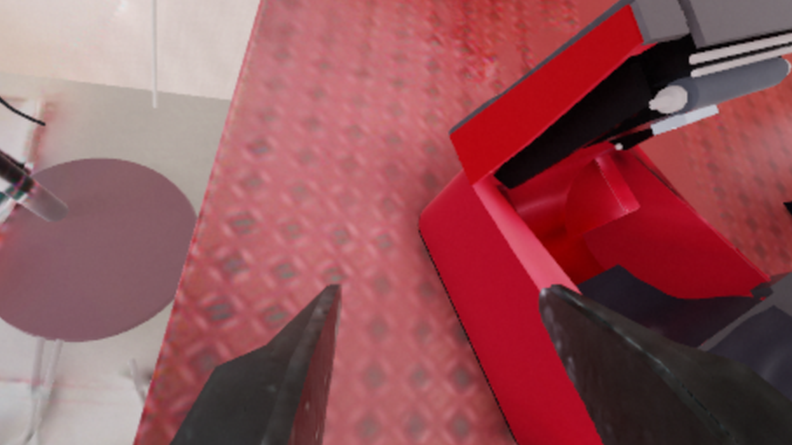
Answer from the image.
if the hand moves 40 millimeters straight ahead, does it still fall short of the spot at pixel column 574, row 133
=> Yep.
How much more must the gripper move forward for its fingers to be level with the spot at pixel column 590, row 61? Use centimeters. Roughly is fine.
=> Around 5 centimeters forward.
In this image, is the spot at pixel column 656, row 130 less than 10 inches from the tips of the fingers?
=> Yep.
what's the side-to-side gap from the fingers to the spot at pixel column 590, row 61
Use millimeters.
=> Just about 48 millimeters to the right.
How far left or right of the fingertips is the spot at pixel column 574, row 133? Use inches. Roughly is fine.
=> It comes to 2 inches to the right.
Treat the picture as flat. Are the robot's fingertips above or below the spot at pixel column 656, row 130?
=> The robot's fingertips appear below the spot at pixel column 656, row 130 in the picture.
